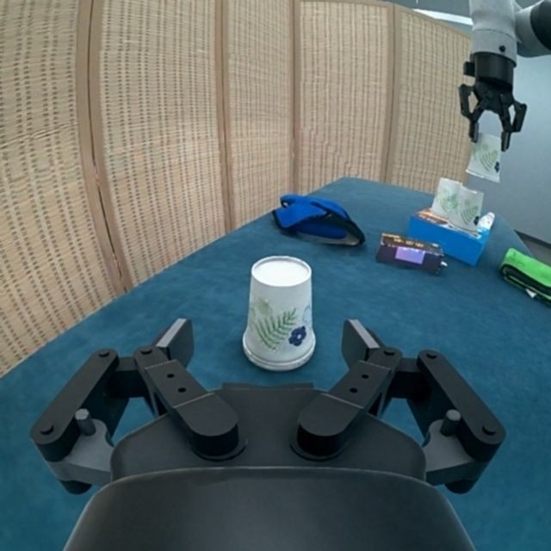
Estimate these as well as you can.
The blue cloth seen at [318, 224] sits 48 cm from the camera.
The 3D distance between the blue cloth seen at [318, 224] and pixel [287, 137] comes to 92 cm.
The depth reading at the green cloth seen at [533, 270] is 36 cm.
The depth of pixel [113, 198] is 58 cm.
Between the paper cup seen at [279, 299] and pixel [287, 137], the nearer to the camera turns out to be the paper cup seen at [279, 299].
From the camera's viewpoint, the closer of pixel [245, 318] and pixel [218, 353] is pixel [218, 353].
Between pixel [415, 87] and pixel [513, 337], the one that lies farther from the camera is pixel [415, 87].
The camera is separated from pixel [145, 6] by 40 cm.
